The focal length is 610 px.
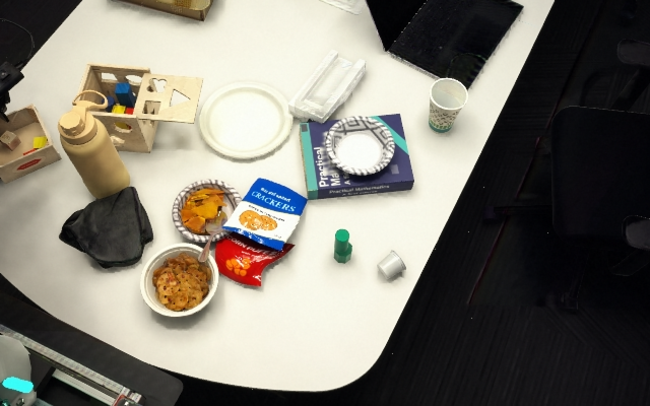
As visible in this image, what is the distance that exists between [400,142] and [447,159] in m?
0.126

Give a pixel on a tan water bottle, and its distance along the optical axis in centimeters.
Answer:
(99, 155), 121.9 centimeters

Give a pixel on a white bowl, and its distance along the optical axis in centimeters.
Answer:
[169, 250], 125.0 centimeters

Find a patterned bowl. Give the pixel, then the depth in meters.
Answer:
(347,148), 1.387 meters

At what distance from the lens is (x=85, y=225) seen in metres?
1.278

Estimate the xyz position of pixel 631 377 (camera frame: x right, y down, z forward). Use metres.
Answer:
(0.976, 0.555, 1.953)

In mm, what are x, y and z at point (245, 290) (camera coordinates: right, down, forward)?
(-166, 183, 1274)

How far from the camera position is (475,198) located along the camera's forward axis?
7.340 ft

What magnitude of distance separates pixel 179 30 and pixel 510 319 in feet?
4.484

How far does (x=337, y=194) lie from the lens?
136.7 cm

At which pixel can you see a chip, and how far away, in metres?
(210, 213), 1.312 metres

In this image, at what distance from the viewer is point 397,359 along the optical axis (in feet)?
6.415

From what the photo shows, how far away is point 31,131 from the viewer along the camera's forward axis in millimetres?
1433

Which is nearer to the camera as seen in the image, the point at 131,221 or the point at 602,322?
the point at 131,221

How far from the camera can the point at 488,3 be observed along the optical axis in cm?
165.7

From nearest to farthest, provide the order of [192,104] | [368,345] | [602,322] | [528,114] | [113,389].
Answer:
[113,389] < [368,345] < [192,104] < [602,322] < [528,114]

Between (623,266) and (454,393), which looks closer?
(623,266)

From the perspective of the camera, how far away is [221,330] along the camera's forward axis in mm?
1234

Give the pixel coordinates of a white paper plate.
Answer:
(262, 121)

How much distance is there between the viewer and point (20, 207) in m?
1.346

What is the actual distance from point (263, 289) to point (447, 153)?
1.769ft

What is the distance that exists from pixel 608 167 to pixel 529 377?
2.281ft

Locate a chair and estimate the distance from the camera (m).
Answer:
(584, 164), 1.808 m
